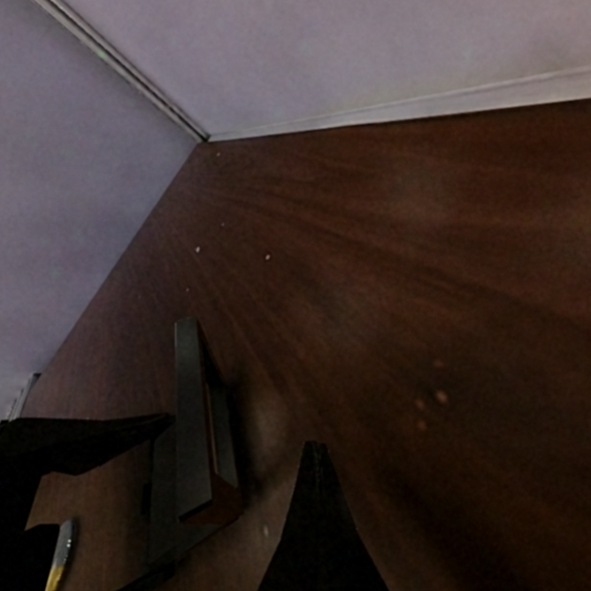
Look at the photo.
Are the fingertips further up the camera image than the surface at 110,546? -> yes
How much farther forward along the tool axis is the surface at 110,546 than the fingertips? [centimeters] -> 4.9
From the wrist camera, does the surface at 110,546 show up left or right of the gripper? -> left
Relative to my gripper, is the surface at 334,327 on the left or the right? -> right
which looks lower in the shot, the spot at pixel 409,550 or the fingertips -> the spot at pixel 409,550
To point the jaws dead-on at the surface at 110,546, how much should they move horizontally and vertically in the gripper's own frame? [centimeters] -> 13.9 to the left, then 13.9 down
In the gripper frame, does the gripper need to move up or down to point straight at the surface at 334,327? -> up
